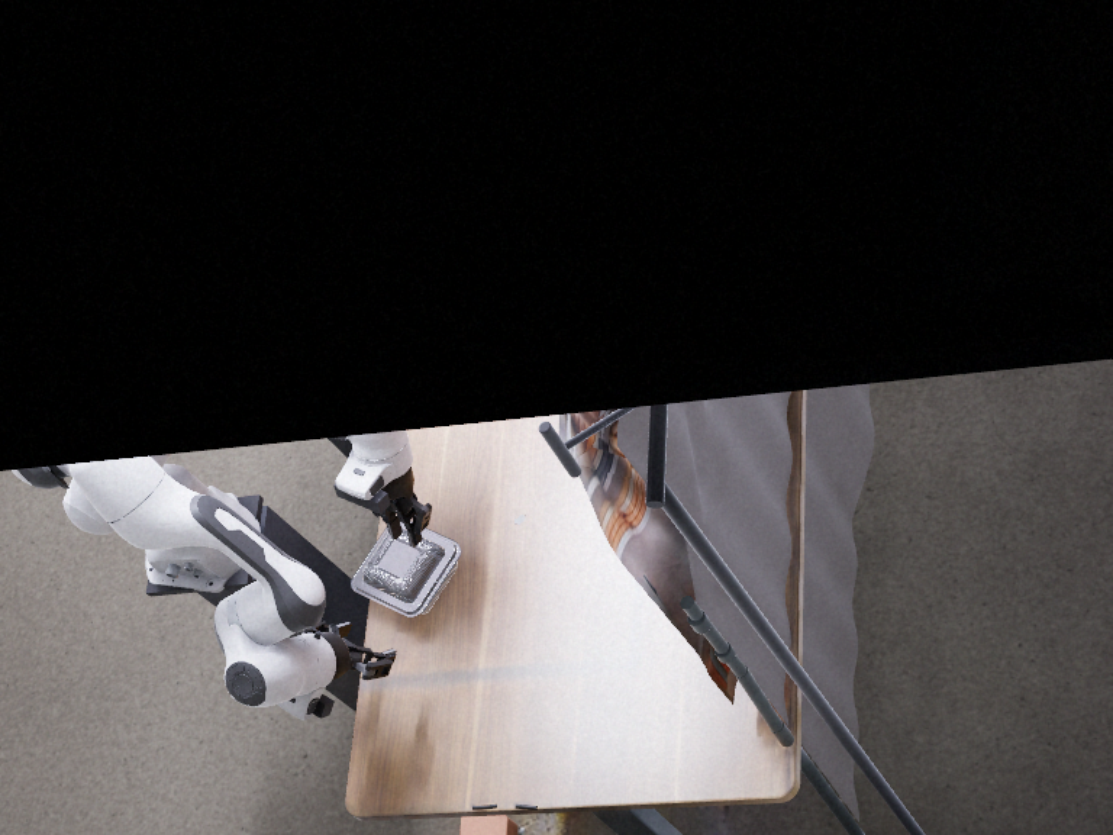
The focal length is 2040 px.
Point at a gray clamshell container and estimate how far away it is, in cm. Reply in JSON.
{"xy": [397, 582], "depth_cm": 333.7}
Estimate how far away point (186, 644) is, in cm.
460.9
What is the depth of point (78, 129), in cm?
186.8
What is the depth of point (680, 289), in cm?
155.0
